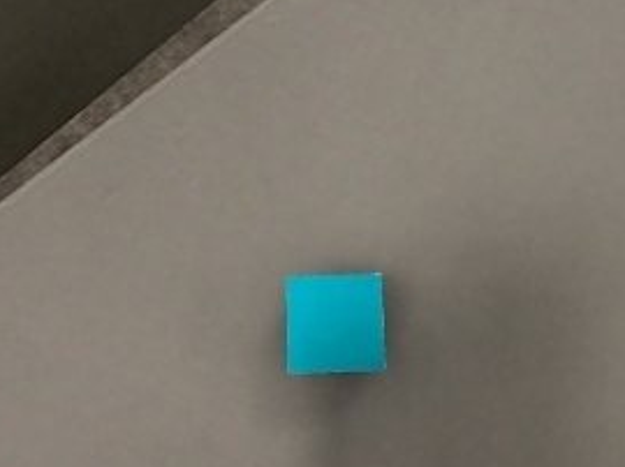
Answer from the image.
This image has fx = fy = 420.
Find the depth of the blue cube at [334, 331]. Give it in inches. 6.8 in
Does the blue cube at [334, 331] fit in 3 in of space side to side? (Y/N) Y
